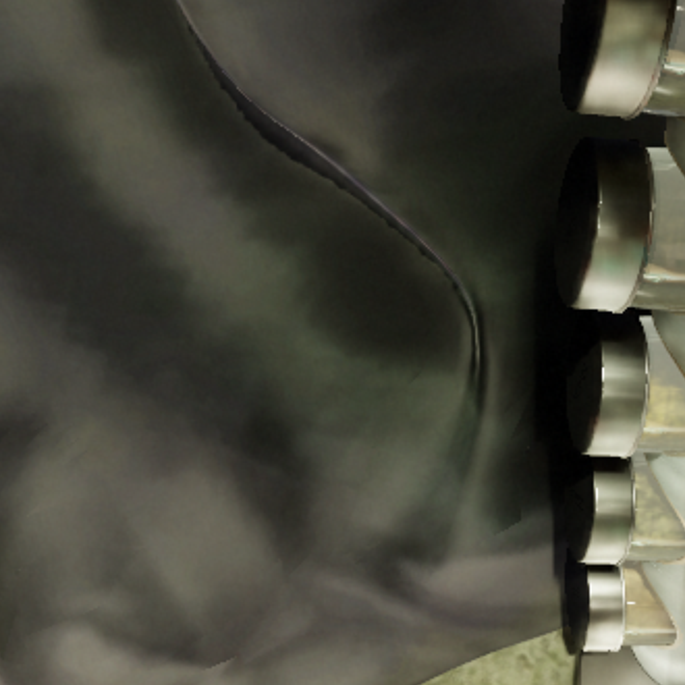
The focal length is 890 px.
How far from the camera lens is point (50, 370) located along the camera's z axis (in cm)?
37.9

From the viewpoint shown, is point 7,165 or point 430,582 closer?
point 7,165

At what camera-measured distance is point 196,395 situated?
38.5cm

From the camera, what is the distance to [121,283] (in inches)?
14.38

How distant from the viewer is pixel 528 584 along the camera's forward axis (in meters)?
0.38

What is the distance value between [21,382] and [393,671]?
7.87 inches

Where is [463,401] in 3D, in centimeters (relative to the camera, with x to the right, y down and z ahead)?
(5.5, 2.7, 39.3)

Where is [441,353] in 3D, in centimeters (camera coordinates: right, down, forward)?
(4.5, 0.5, 39.8)

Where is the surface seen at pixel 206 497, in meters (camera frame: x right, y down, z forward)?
(-0.059, 0.068, 0.396)

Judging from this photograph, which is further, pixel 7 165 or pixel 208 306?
pixel 208 306

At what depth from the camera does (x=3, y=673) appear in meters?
0.37

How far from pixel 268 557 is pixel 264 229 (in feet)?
0.46

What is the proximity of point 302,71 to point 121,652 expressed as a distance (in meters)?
0.25

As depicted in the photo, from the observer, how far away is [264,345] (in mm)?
378

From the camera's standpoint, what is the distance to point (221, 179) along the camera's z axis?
0.36 metres

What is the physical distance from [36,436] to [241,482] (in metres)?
0.09

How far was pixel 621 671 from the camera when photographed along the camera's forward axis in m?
0.35

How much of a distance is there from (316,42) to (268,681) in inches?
10.43

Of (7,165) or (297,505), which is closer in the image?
(7,165)

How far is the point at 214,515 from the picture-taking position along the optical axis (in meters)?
0.40

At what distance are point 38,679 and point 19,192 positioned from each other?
196 millimetres
